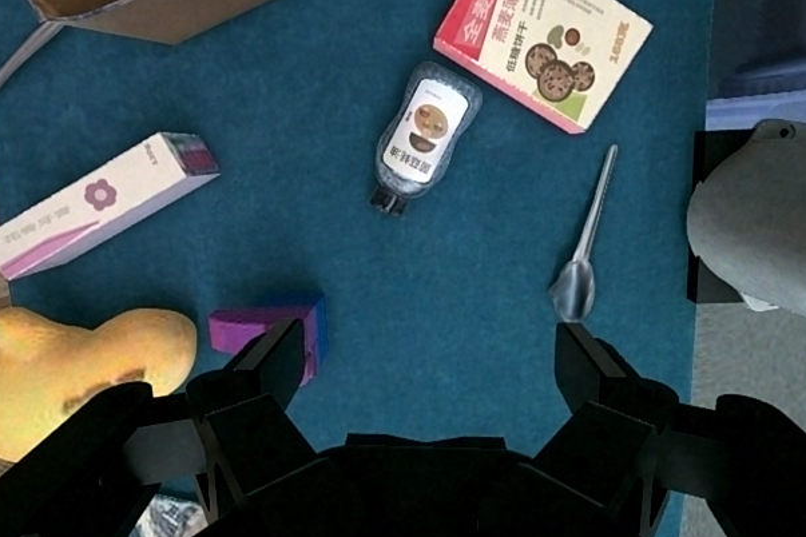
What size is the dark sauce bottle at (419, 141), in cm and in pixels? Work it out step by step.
Actual size ≈ 11.9 cm
Edges: (394, 193), (454, 73)
Apparent size = sqrt((454 - 394)^2 + (193 - 73)^2) = 134 px
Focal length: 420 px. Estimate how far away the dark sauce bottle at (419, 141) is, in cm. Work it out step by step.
Distance = focal length * actual size / apparent size = 420 * 11.9 / 134 = 37.3 cm
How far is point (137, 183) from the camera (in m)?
0.368
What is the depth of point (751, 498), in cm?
8.6
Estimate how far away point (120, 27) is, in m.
0.339
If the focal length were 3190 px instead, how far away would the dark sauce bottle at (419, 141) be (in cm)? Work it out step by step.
Distance = focal length * actual size / apparent size = 3190 * 11.9 / 134 = 283.3 cm
